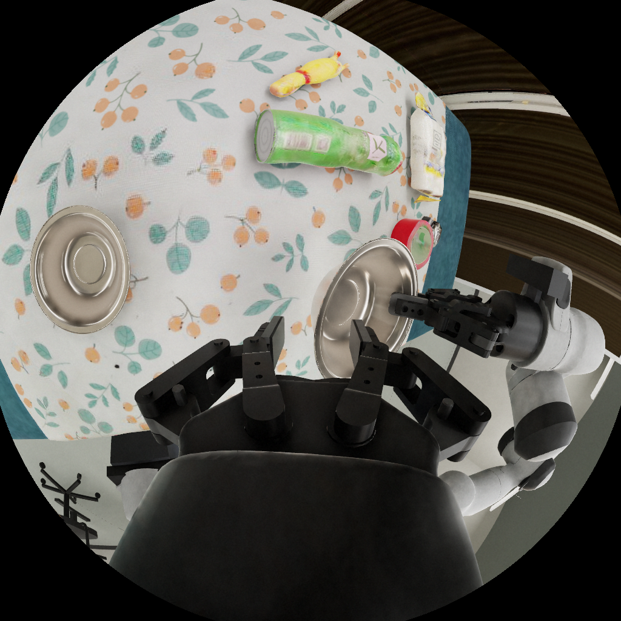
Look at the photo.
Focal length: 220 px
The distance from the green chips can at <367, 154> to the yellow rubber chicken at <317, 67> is 15.2 cm.
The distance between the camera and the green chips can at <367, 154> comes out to 23.4 cm.
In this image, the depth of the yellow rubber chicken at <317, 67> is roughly 17.1 cm.
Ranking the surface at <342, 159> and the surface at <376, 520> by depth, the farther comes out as the surface at <342, 159>.
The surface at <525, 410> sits 17.3 cm from the camera.
